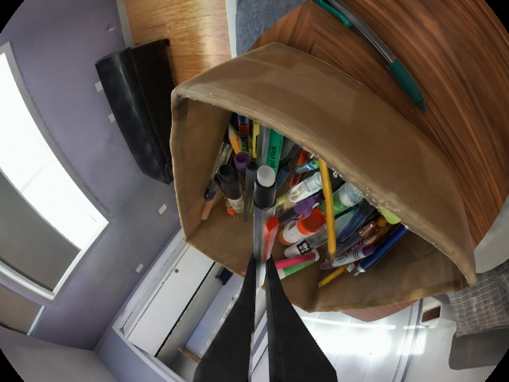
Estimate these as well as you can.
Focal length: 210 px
**Question:** Determine if the end effector, advanced 1 inch along its pointing direction, would still be short of the purple gripped pen at (306, 207). Write 1 for yes and 0 for no.
**Answer:** 1

**Question:** Could you work out how far sideways the hand needs to shift to line up with the purple gripped pen at (306, 207) in inches?
**Answer:** 1.6 right

**Question:** How much should the end effector move right or left, up or down, and forward or back to get to the green gripped pen at (351, 17) in inches?
**Answer:** 2.3 right, 5.7 up, 2.1 forward

